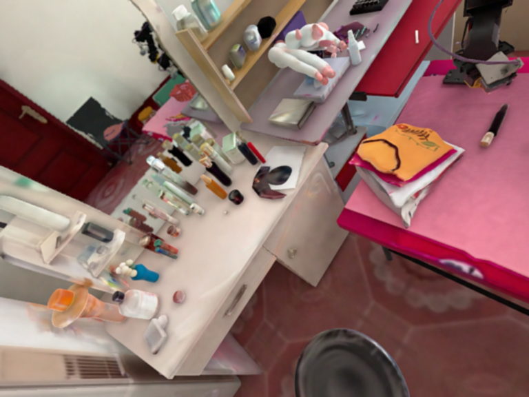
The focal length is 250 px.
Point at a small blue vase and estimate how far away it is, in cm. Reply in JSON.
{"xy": [142, 271], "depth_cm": 88.8}
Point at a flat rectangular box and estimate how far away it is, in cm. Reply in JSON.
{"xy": [301, 110], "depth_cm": 91.0}
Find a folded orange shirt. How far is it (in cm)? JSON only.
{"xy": [403, 157], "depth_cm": 78.2}
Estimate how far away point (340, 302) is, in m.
1.239
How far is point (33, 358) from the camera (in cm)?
65.2
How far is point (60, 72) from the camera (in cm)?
71.9
